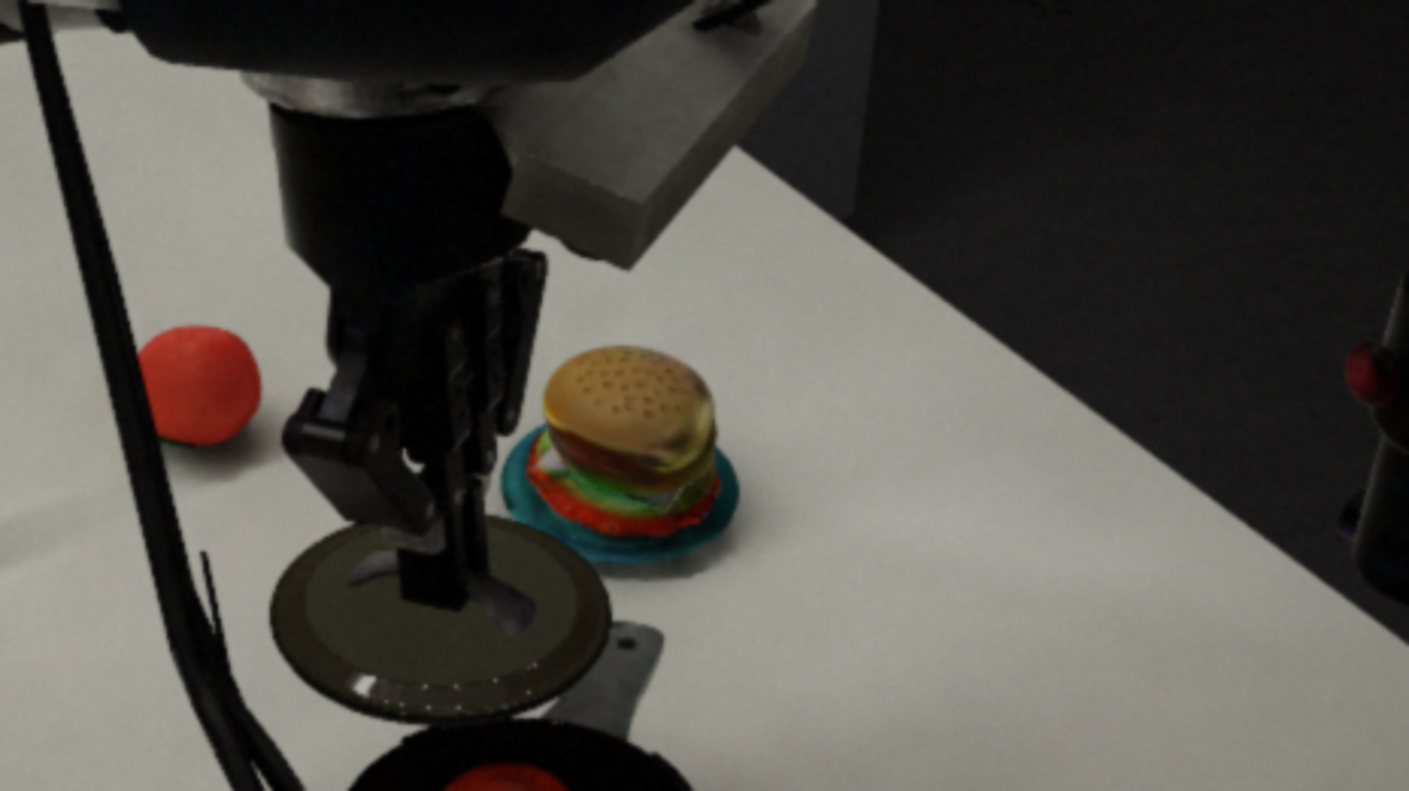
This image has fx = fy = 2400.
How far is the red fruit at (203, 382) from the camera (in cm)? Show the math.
True size ≈ 5.1 cm
Edge pixels: (189, 324), (218, 441)
Size in pixels = √((218 - 189)² + (441 - 324)²) = 121 px
Distance from the camera = focal length × true size / size in pixels = 2400 × 5.1 / 121 = 101.2 cm
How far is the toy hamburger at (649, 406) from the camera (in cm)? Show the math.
True size ≈ 6.9 cm
Edge pixels: (542, 406), (715, 406)
Size in pixels = 715 - 542 = 173 px
Distance from the camera = focal length × true size / size in pixels = 2400 × 6.9 / 173 = 95.7 cm
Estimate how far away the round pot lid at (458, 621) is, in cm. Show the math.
True size ≈ 11.0 cm
Edge pixels: (273, 634), (611, 612)
Size in pixels = √((611 - 273)² + (634 - 612)²) = 339 px
Distance from the camera = focal length × true size / size in pixels = 2400 × 11.0 / 339 = 77.9 cm
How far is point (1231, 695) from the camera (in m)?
0.92
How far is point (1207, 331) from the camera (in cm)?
244.4
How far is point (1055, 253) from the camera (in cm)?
255.2
